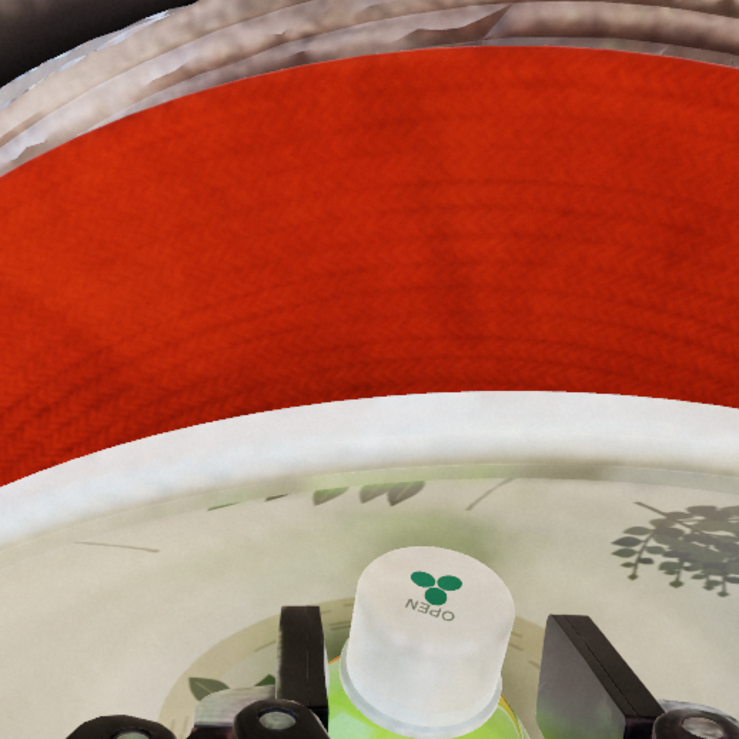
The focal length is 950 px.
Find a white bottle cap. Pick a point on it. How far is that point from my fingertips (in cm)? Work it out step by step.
Where the fingertips would meet: pixel (427, 659), depth: about 17.1 cm
White bottle cap: pixel (437, 659), depth: about 16.9 cm
Forward = object depth - fingertip depth = 16.9 - 17.1 = -0.2 cm
Right of the fingertips: about 0.1 cm
Down from the fingertips: about 0.0 cm
Distance = sqrt(forward^2 + right^2 + down^2) = sqrt((-0.2)^2 + 0.1^2 + 0.0^2) = 0.2 cm
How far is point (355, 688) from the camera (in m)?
0.19
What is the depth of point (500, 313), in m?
0.18
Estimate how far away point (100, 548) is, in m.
0.19
